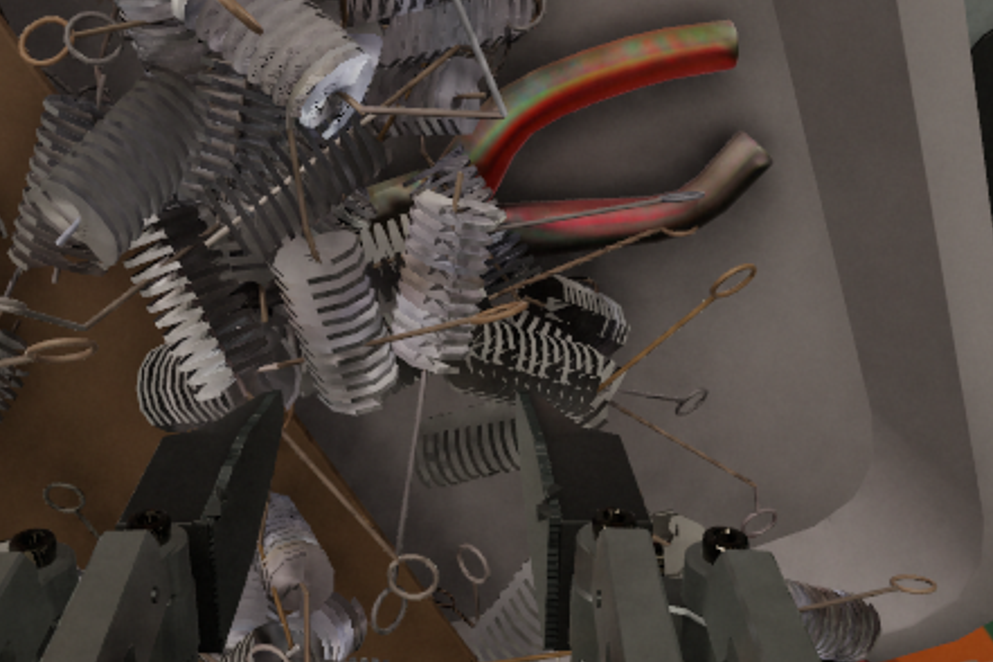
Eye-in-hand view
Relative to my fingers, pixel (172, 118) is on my left.
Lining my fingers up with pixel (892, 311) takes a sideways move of 13.9 centimeters right.
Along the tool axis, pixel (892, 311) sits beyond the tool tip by 10.6 centimeters.
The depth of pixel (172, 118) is 21.7 centimeters.
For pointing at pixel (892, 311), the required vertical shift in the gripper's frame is down.
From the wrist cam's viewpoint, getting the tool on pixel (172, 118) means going up.
